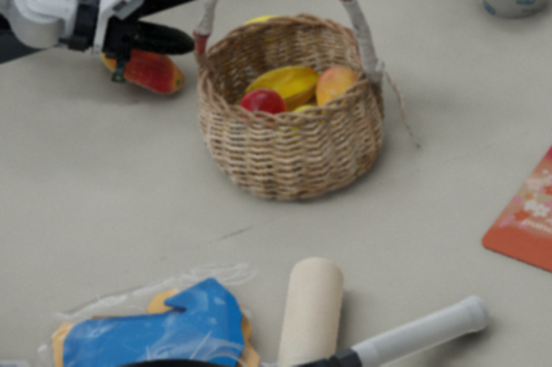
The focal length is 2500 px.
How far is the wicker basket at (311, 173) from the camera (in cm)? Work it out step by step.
True size ~ 21.8 cm
Edge pixels: (198, 120), (371, 39)
Size in pixels = sqrt((371 - 198)**2 + (120 - 39)**2) = 191 px
Distance = focal length * true size / size in pixels = 2500 * 21.8 / 191 = 285.3 cm
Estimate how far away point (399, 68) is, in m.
2.906
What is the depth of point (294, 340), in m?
2.534
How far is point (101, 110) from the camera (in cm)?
289.9
